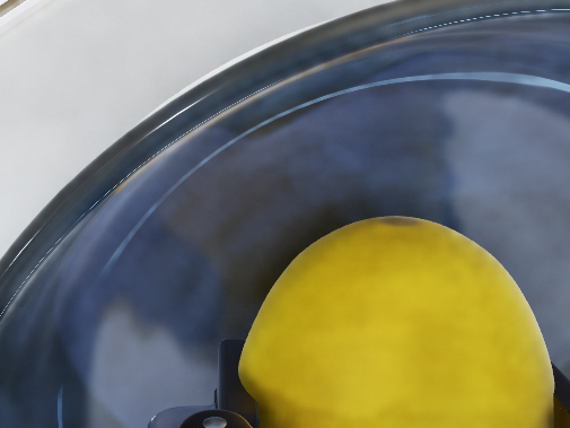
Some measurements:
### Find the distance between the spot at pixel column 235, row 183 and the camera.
15.2 cm

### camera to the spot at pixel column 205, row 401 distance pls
18.0 cm

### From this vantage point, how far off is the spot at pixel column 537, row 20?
10.7 cm

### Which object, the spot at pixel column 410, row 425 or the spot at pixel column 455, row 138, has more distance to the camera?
The spot at pixel column 455, row 138

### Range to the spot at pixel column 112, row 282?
15.2 cm

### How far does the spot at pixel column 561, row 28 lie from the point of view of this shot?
11.6 cm

